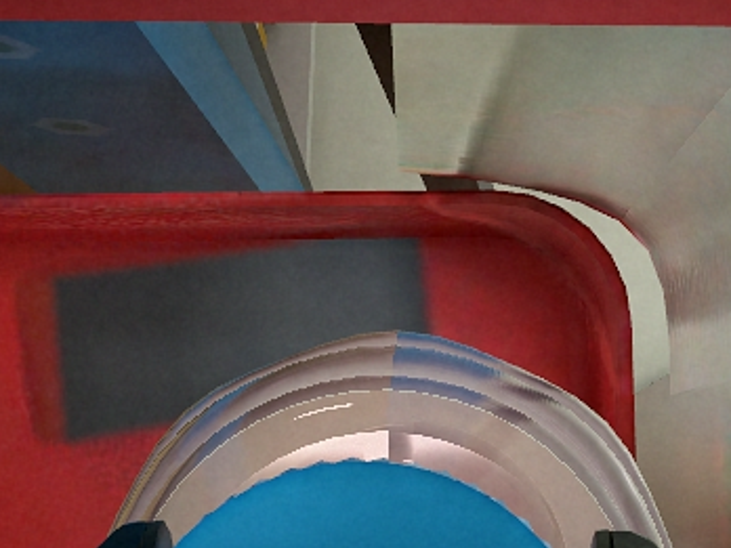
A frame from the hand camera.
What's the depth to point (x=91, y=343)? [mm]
around 301 millimetres
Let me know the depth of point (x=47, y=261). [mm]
around 303 millimetres
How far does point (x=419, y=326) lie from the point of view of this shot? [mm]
around 299 millimetres
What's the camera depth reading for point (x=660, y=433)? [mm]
around 946 millimetres
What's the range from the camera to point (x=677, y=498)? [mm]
around 933 millimetres
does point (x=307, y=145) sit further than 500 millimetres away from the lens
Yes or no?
yes
